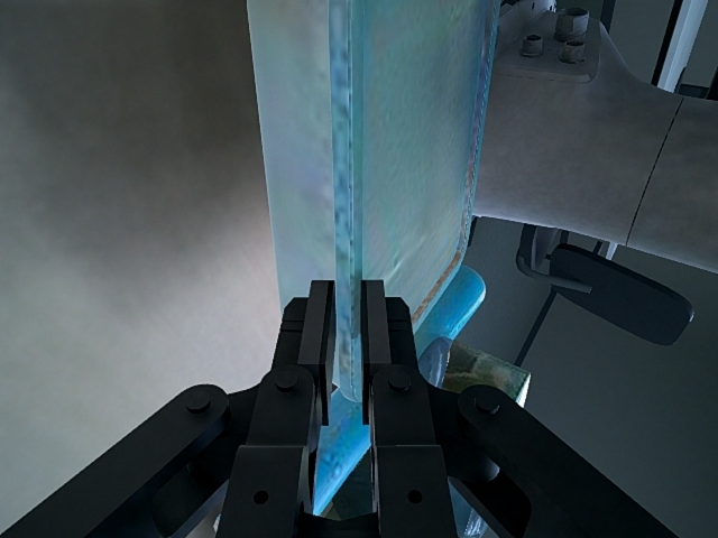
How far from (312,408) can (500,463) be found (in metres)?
0.040

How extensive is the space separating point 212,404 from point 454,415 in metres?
0.052

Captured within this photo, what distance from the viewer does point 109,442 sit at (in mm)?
213

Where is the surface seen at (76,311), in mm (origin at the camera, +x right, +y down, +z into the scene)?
(-100, 15, 180)

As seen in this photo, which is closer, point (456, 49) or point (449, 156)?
point (456, 49)

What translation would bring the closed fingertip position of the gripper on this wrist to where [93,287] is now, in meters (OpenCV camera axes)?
(-0.092, -0.008, 0.032)

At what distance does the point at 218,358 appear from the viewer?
25.3 cm

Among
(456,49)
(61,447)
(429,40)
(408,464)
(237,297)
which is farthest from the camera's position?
(237,297)

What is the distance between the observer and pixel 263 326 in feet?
0.906

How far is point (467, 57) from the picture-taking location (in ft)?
0.606

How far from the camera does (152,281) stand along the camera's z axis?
203mm

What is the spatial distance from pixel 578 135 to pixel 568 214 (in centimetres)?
5.7

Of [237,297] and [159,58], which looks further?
[237,297]

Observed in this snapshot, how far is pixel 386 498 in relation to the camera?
0.277 feet

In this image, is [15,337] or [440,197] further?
[440,197]

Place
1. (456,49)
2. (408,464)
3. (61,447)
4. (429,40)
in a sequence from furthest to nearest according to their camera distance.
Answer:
(61,447), (456,49), (429,40), (408,464)

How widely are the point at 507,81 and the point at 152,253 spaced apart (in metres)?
0.274

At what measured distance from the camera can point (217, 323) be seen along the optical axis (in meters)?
0.244

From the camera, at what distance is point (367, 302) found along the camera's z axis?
139 millimetres

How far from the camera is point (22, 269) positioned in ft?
0.522

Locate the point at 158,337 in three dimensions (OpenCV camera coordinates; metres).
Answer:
(-0.085, 0.029, 0.216)

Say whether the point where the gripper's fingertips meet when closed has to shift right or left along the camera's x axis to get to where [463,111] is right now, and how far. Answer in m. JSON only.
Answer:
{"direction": "right", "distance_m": 0.044}

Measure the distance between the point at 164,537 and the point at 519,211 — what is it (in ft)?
1.138

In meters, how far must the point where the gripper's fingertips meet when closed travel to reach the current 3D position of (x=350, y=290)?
0.009

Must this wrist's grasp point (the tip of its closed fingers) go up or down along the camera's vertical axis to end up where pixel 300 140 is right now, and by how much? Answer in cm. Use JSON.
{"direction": "up", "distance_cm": 4.9}

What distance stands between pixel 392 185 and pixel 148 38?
0.095 metres

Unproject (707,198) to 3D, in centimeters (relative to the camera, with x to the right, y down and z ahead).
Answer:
(21.3, -4.3, 31.1)
